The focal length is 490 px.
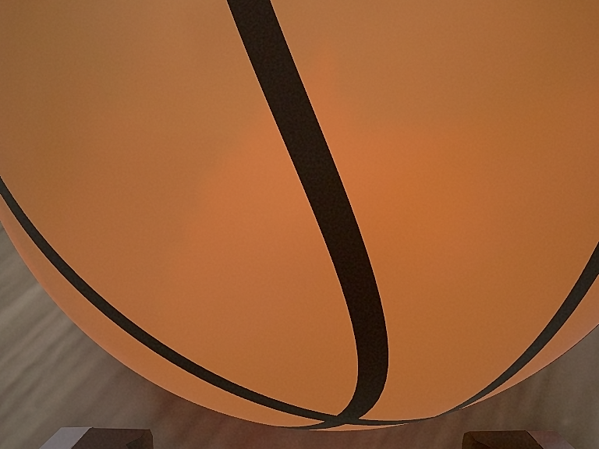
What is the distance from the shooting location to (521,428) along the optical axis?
0.12 meters

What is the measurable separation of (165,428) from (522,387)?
0.09m

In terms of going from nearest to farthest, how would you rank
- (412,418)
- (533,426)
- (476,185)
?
(476,185) < (412,418) < (533,426)

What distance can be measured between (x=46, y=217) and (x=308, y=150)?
31mm

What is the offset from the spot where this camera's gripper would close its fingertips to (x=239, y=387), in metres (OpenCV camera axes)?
(-0.008, -0.023, -0.029)

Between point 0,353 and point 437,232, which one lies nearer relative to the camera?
point 437,232

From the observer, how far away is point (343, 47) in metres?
0.04

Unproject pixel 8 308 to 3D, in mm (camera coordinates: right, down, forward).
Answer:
(-83, 24, 141)

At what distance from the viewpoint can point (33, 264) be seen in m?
0.06

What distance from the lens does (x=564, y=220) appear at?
1.80 inches

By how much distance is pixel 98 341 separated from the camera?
6.7 cm

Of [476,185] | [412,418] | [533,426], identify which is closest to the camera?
[476,185]

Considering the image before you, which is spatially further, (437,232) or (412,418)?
(412,418)

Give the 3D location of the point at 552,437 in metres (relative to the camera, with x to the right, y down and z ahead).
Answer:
(0.041, 0.034, 0.079)

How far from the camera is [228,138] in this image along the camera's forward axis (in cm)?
4.1

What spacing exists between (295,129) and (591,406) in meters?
0.12

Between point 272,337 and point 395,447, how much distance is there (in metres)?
0.08

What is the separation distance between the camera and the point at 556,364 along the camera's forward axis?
12.4 centimetres

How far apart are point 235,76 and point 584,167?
32 mm

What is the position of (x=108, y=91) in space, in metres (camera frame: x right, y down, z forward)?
(-0.017, -0.012, 0.043)

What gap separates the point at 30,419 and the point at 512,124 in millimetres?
130

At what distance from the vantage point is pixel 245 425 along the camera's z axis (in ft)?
0.39

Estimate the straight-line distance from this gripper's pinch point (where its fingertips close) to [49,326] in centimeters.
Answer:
8.8

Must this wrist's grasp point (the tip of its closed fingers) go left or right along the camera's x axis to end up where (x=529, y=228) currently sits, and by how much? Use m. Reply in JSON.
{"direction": "right", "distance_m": 0.020}

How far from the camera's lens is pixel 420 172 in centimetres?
4.1

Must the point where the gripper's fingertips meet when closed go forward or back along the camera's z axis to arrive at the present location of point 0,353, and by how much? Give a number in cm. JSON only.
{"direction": "forward", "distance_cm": 4.6}
